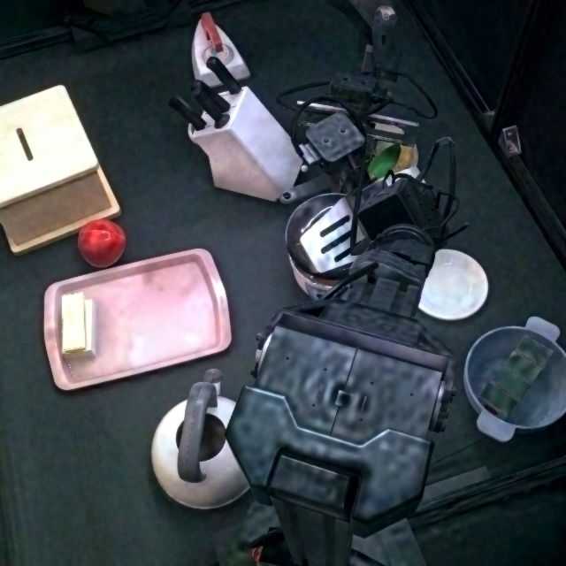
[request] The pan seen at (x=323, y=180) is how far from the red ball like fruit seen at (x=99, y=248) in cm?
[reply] approx. 30.2 cm
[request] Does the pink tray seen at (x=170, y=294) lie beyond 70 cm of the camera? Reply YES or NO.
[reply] YES
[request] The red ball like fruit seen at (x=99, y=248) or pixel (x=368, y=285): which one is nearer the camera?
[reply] pixel (x=368, y=285)
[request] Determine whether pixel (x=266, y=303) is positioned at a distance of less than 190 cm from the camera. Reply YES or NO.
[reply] YES
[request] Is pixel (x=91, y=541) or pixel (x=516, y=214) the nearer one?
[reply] pixel (x=91, y=541)
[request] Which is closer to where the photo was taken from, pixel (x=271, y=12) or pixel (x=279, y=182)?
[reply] pixel (x=279, y=182)
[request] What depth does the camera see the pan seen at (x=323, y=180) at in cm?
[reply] approx. 97.1 cm
